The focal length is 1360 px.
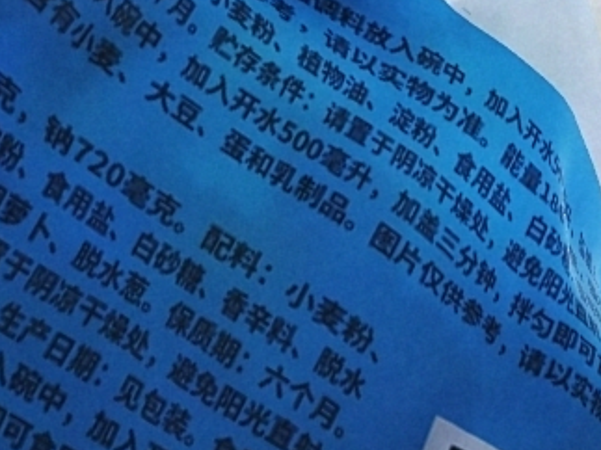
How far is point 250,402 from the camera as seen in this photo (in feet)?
0.300

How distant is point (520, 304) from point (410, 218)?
1.2 centimetres

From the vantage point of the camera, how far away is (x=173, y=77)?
92 millimetres

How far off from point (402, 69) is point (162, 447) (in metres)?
0.034

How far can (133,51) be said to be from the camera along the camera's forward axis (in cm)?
9.1

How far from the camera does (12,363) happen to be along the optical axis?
8.3 centimetres

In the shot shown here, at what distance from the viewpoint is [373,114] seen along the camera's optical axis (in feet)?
0.324

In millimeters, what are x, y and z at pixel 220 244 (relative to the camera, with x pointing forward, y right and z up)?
(92, -5, -1)

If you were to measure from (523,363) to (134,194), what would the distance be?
3.3cm

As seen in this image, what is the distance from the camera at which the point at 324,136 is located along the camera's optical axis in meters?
0.097

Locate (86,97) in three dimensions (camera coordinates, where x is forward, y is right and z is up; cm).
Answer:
(8.8, -1.4, 0.8)

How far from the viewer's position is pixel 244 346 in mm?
92

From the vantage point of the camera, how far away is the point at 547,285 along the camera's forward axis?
0.343ft

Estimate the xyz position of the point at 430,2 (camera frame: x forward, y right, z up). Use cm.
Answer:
(10.5, 1.0, 1.7)

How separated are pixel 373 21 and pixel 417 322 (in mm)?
24

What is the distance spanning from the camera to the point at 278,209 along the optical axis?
0.094 metres

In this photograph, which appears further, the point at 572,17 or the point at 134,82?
the point at 572,17

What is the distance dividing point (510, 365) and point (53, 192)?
0.037m
